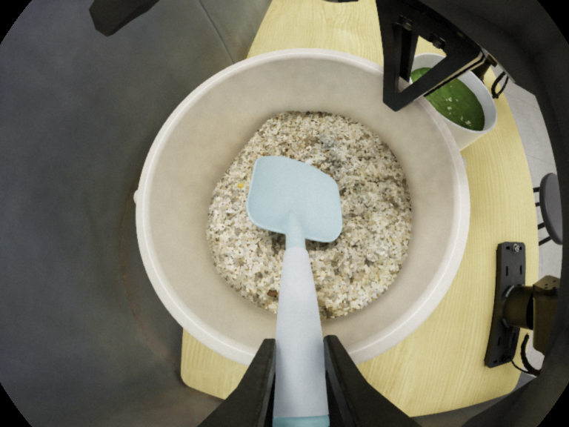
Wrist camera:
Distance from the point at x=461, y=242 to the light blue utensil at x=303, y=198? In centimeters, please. 12.3
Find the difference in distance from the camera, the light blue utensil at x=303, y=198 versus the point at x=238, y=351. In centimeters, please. 8.1
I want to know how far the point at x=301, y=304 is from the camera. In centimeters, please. 10.0
